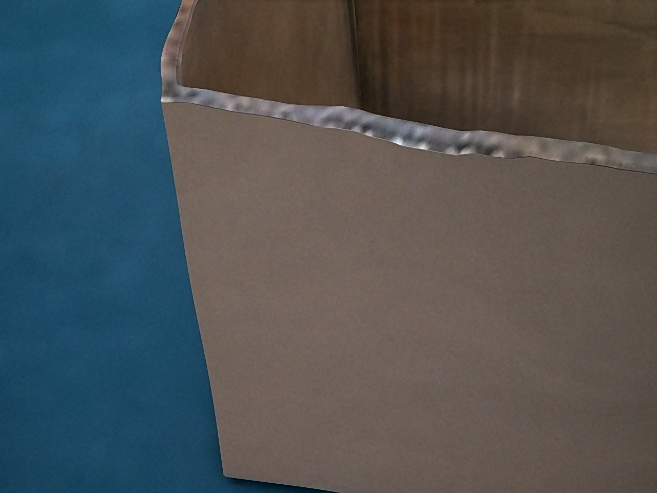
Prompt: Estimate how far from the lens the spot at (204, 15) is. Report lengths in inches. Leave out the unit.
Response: 16.1

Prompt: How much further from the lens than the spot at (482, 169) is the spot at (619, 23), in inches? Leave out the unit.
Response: 5.9

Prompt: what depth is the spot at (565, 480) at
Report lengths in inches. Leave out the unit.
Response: 18.8

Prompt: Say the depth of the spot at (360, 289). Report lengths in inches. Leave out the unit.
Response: 16.9

